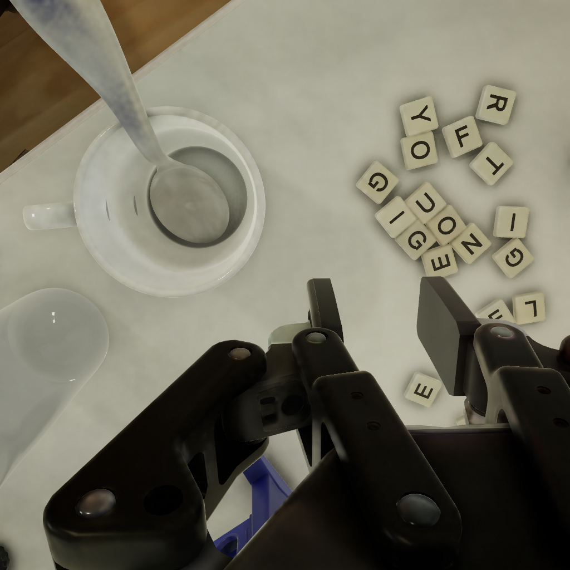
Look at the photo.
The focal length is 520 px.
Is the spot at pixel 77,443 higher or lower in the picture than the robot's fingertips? lower
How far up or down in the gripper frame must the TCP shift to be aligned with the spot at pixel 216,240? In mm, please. down by 28 millimetres
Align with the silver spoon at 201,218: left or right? left
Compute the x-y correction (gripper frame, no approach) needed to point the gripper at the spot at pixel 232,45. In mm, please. left by 55 millimetres, then up by 83 millimetres
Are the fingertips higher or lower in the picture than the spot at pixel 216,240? lower
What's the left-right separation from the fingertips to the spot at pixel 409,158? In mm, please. right by 51 millimetres
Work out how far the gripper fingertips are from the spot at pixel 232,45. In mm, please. ~206 millimetres
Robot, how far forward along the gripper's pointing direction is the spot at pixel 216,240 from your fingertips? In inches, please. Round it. ~6 inches
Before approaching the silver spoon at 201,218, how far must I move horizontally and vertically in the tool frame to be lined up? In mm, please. left by 76 millimetres, then down by 12 millimetres
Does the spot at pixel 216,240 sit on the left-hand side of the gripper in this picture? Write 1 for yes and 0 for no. 1
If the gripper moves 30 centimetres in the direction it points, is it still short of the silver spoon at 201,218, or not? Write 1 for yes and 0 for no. 0
